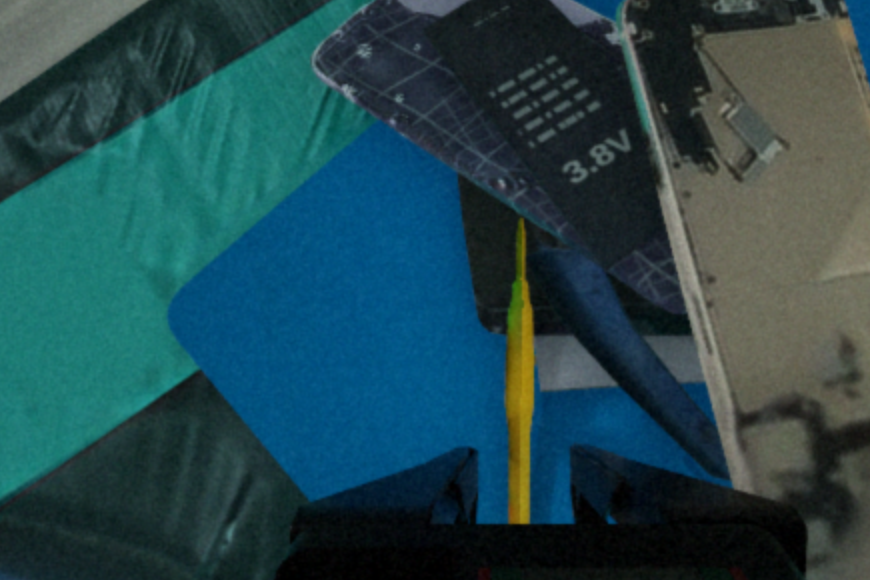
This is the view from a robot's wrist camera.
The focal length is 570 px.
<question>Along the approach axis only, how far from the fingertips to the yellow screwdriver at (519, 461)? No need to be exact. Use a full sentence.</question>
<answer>Along the tool axis, the yellow screwdriver at (519, 461) sits beyond the tool tip by 2 cm.</answer>
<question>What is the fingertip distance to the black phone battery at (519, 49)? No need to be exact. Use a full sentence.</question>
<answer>The gap from the gripper tips to the black phone battery at (519, 49) is around 13 cm.</answer>
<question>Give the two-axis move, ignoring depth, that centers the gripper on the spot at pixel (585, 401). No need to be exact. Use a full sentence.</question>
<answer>The sideways and vertical offset from the gripper's axis to the spot at pixel (585, 401) is 2 cm right and 0 cm up.</answer>
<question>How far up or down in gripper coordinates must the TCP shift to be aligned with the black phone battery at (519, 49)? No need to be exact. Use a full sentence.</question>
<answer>The up/down offset of the black phone battery at (519, 49) from the tool axis, in the end effector's frame, is 12 cm up.</answer>
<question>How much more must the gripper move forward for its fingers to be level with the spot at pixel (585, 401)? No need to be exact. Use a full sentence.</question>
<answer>Projected onto the approach axis, the distance from the fingertips to the spot at pixel (585, 401) comes to 4 cm.</answer>
